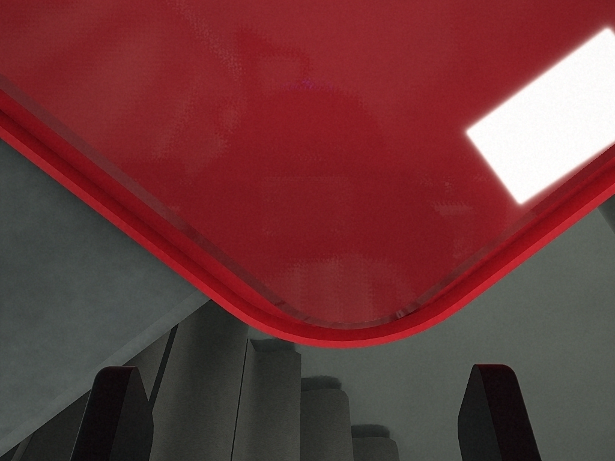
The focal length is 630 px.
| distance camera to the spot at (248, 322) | 15 centimeters |
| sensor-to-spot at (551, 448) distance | 123 centimeters |
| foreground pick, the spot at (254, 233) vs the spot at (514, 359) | the spot at (254, 233) |
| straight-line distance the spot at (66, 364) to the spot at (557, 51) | 14 centimeters |
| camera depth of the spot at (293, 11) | 10 centimeters |
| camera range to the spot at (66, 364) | 17 centimeters |
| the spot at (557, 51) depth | 10 centimeters |
